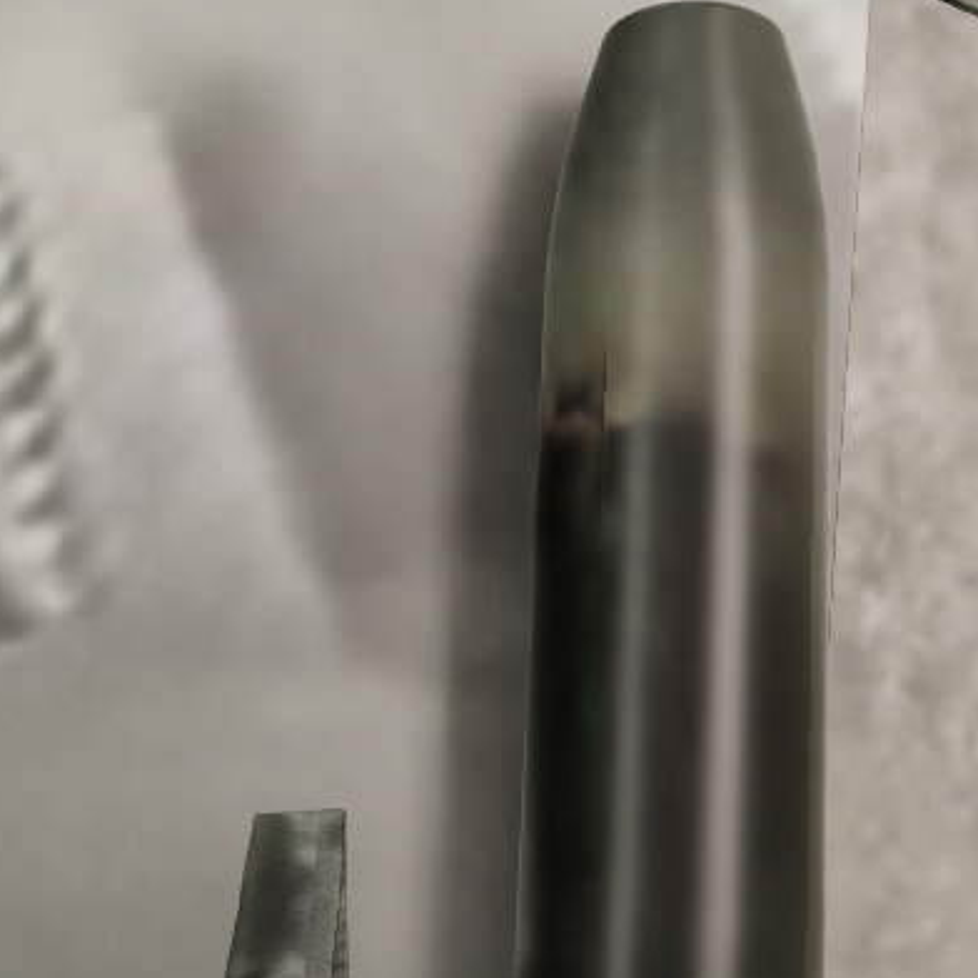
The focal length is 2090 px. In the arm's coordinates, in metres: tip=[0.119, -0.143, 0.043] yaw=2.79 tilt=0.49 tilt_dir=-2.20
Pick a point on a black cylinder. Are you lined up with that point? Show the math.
Black cylinder: at (689, 195)
Spot straight below the gripper: (484, 884)
Error right in the picture ≈ 0.021 m
Error up in the picture ≈ 0.087 m
Picture right, in the arm's axes = (cos(yaw), sin(yaw)) = (cos(2.79), sin(2.79)) = (-0.939, 0.344)
Picture up, in the arm's axes = (-sin(yaw), cos(yaw)) = (-0.344, -0.939)
Move = error right · picture right + error up · picture up = 0.021 · (-0.939, 0.344) + 0.087 · (-0.344, -0.939) = (-0.050, -0.074) m
Goal = tip + move = (0.119, -0.143) + (-0.050, -0.074) = (0.069, -0.217) m
Length of the move = √((-0.050)² + (-0.074)²) = 0.089 m
Lined up (within 0.02 m)? 0.089 ≥ 0.02, so no
